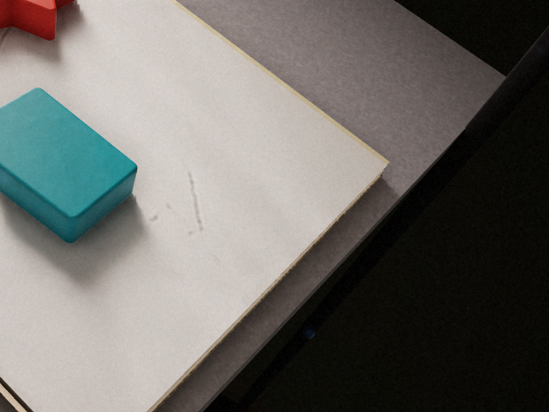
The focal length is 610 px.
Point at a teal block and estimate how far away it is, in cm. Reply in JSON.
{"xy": [70, 197], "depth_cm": 23.0}
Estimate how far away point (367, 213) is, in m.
0.30
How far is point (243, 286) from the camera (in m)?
0.24
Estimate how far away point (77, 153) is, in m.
0.24
